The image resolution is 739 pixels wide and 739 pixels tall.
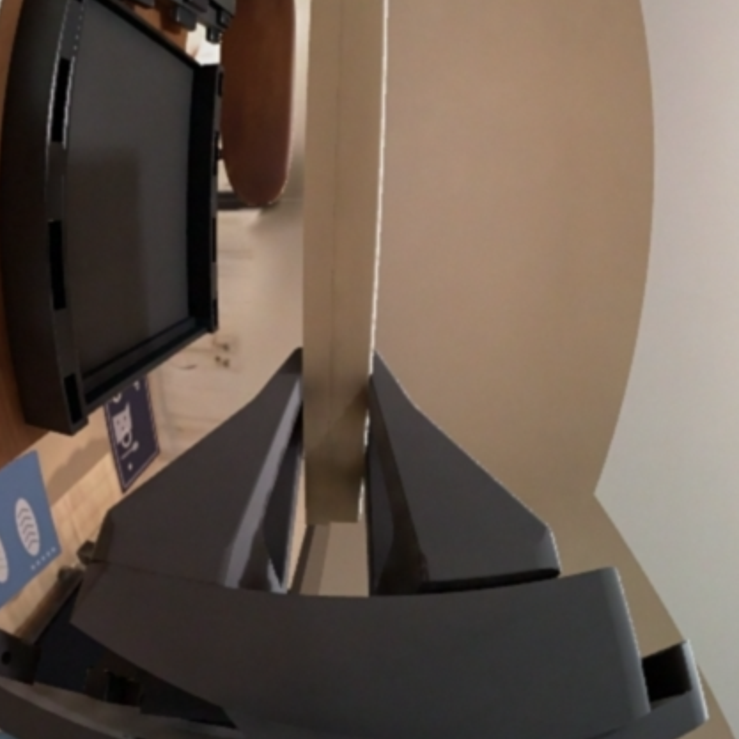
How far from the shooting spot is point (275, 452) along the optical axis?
2.84 inches

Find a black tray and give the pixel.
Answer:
(126, 128)

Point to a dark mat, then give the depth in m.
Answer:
(135, 452), 1.648 m

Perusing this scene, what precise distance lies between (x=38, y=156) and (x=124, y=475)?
170.8 cm

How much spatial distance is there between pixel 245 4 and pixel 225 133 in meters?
0.24

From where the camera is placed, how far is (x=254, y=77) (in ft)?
1.84

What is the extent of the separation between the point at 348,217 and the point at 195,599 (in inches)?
2.86

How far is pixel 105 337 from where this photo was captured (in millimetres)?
342

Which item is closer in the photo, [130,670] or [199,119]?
[199,119]

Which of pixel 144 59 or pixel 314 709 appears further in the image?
pixel 144 59

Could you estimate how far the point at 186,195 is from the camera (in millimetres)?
478

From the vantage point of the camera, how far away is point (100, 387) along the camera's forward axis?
0.32 meters

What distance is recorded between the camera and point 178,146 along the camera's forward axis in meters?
0.42

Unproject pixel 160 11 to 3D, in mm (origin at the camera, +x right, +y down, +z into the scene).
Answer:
(-249, -423, 325)

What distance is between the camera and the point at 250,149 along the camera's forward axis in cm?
61.4

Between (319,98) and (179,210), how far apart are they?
18.75 inches

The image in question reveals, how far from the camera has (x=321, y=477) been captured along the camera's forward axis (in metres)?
0.11

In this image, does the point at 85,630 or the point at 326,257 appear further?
the point at 326,257

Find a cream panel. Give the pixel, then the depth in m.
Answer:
(350, 110), 0.072 m

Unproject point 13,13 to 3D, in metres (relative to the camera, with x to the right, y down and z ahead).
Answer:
(-0.260, -0.249, 0.141)
